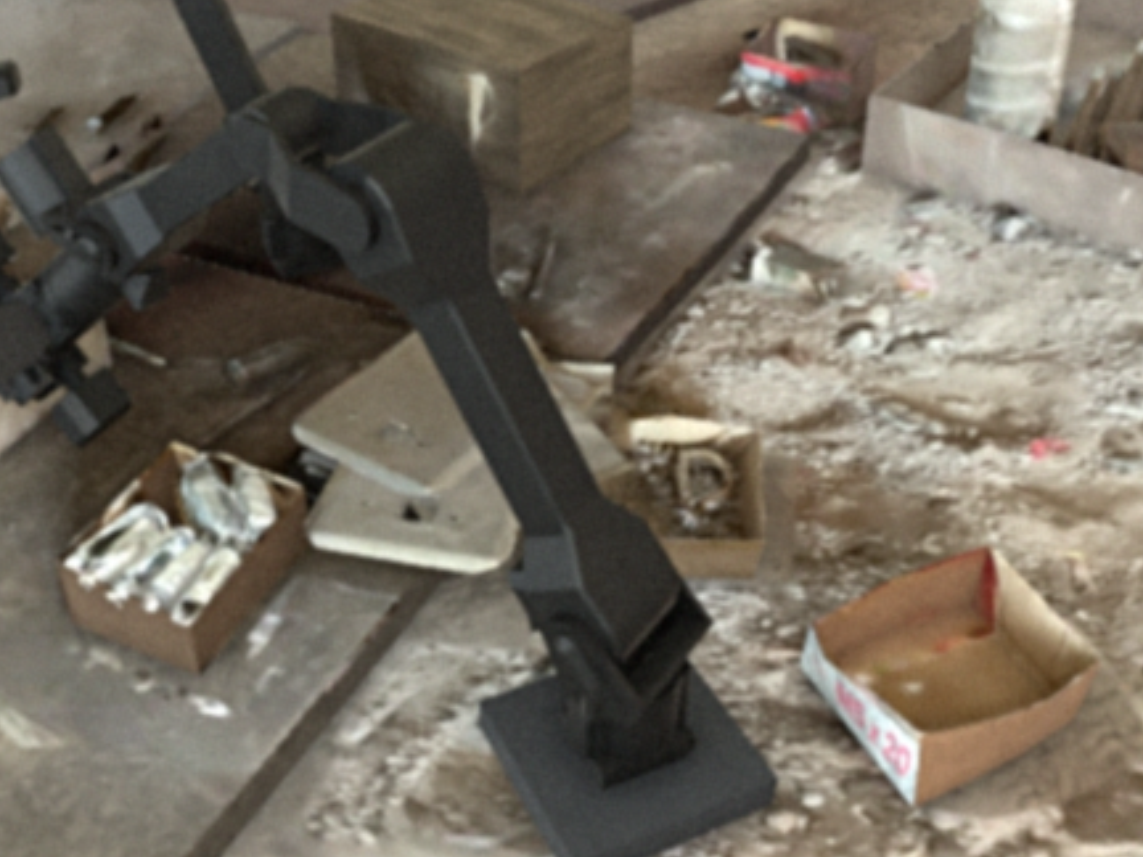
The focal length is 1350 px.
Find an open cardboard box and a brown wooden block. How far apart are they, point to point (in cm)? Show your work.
Open cardboard box: pixel (683, 432), depth ≈ 107.5 cm
Brown wooden block: pixel (488, 43), depth ≈ 137.1 cm
Difference in the image plane ≈ 40.6 cm
Depth difference = 137.1 − 107.5 = 29.6 cm
Total distance = √(difference in the image plane² + depth difference²) = √(40.6² + 29.6²) = 50.2 cm
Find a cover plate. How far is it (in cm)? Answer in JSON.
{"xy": [472, 551], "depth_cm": 90.1}
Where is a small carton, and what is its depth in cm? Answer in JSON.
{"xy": [845, 62], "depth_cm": 167.2}
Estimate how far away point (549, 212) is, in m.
1.354
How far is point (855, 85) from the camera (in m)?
1.568
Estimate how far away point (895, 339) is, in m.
1.202
